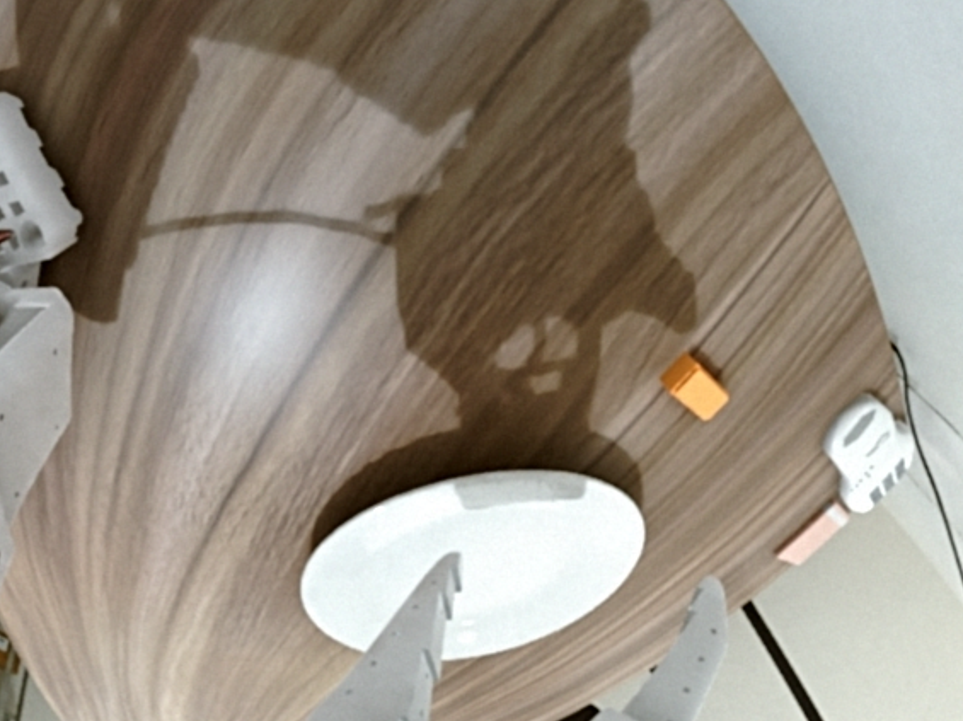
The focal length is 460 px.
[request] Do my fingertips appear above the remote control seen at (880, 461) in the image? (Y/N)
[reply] N.
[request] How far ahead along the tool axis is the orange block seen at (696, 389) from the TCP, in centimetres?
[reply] Approximately 6 cm.
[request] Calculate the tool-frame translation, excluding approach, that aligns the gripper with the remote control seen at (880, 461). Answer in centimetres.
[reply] The alignment correction needed for the remote control seen at (880, 461) in the tool frame is 29 cm to the right and 8 cm down.
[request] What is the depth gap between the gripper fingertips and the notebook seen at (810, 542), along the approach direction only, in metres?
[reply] Something like 0.17 m.
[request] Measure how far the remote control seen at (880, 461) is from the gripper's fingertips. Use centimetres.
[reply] Looks like 33 cm.
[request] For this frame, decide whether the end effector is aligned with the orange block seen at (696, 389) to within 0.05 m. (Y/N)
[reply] N
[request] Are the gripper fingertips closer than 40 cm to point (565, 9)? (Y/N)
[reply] Y
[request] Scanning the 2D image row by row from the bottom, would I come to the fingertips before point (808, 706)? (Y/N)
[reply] N.
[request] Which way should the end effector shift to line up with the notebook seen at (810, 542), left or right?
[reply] From what I can see, right.
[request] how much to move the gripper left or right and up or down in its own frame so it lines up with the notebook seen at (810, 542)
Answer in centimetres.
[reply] It's 28 cm to the right and 19 cm down.
